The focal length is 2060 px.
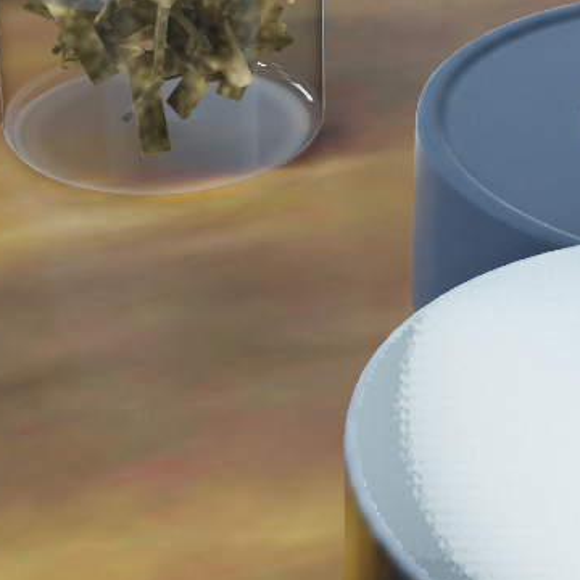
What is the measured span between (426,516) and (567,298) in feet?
0.134

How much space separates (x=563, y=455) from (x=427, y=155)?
8.1 cm

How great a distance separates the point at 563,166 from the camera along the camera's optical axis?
0.871 ft

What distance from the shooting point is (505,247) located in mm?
254

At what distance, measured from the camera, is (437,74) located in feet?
0.945

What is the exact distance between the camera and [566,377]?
0.205 metres

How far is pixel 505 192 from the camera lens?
0.260m

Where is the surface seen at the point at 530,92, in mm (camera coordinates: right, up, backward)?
(33, 27, -285)

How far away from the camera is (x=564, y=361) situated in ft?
0.682

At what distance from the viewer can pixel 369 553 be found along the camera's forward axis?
0.189m

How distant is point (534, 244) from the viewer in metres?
0.250

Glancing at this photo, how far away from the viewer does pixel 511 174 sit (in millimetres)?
264

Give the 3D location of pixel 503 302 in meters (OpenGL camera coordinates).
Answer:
(0.022, -0.001, -0.219)

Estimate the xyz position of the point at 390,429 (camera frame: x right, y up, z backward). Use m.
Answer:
(0.010, -0.013, -0.199)

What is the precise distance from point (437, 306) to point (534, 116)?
0.067 metres
